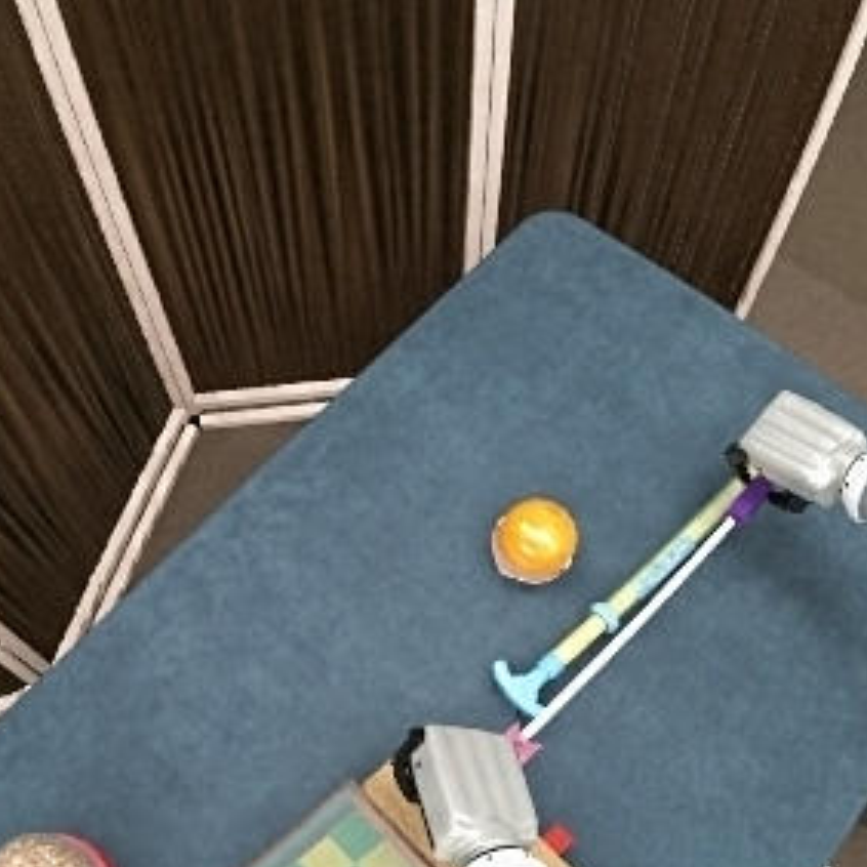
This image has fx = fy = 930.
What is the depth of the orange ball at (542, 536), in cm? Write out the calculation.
Actual size: about 7.6 cm
Endpoints: (498, 536), (577, 536)
Apparent size = 577 - 498 = 79 px
Depth = focal length * actual size / apparent size = 930 * 7.6 / 79 = 89.5 cm
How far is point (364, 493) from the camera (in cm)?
96.6
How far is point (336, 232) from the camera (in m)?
1.405
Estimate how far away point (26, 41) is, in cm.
101.3
